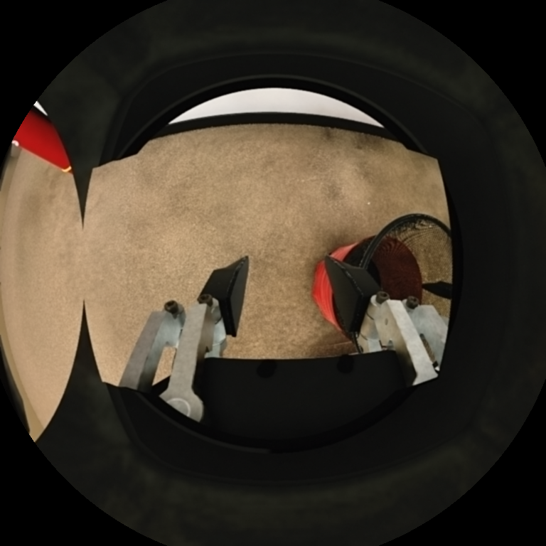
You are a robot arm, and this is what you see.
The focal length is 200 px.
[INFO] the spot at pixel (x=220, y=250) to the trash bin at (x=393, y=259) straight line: 15.6 inches.
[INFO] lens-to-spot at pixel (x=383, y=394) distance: 1.4 inches.
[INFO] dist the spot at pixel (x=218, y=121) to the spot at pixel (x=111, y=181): 14.9 inches.
